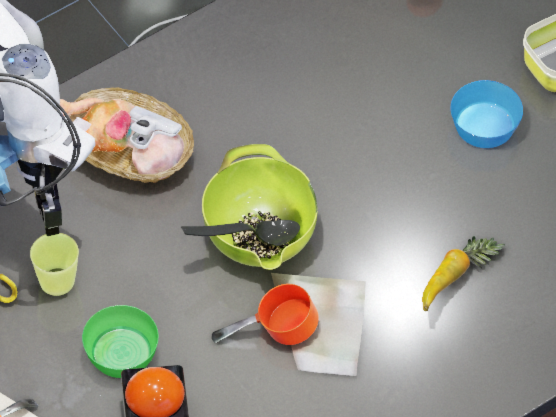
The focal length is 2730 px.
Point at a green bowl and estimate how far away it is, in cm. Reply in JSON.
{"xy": [130, 330], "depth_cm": 430.6}
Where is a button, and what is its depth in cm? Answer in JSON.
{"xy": [146, 393], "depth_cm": 410.8}
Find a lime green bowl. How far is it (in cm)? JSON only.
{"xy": [234, 182], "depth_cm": 441.0}
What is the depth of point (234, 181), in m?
4.409
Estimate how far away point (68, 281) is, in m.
4.316
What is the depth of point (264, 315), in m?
4.292
